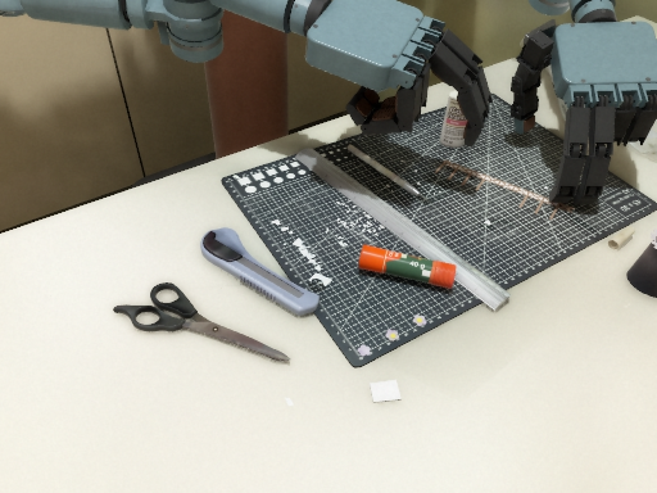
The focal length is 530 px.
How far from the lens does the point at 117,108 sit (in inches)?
55.08

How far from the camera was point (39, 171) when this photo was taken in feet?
4.52

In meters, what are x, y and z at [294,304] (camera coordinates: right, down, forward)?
(-0.032, 0.055, 0.498)

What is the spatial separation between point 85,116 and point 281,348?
1.14 m

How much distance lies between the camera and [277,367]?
18.33 inches

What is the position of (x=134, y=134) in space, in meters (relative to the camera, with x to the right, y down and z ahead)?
(-0.545, -0.315, 1.477)

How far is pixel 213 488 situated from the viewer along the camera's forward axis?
392 millimetres

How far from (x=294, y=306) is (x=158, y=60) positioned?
112.0 centimetres

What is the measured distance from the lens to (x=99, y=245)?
0.56 m

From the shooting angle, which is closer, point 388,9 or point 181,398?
point 181,398

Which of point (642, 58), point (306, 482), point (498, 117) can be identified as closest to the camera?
point (306, 482)

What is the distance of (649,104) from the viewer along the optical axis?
0.57 meters

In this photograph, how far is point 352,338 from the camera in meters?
0.49

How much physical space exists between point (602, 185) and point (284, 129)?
25.18 inches

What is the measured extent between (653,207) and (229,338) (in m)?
0.53

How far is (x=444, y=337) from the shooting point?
0.50 m

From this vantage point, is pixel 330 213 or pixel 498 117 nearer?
pixel 330 213
